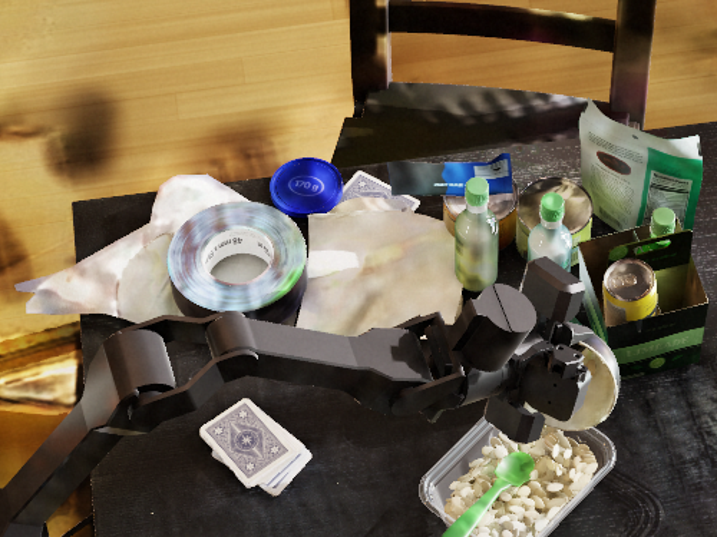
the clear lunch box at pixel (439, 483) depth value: 2.23 m
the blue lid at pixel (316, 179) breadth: 0.09 m
